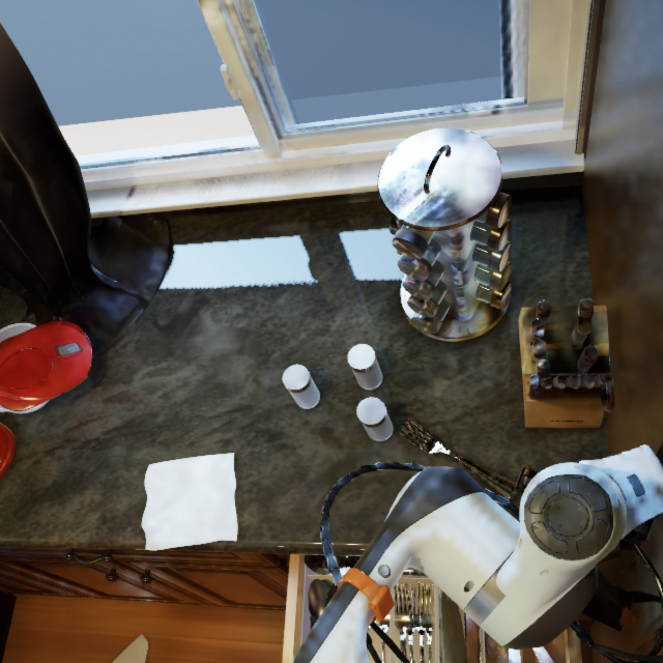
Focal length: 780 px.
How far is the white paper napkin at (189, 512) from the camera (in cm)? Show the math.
Real size ~ 14.6 cm
Edges: (184, 457), (193, 544)
Size in the image = sqrt((193 - 184)**2 + (544 - 457)**2) = 87 px
Depth = focal length * real size / size in the image = 780 * 14.6 / 87 = 130.9 cm
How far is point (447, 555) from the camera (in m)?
0.703
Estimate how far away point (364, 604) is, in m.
0.671
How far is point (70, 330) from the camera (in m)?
1.416
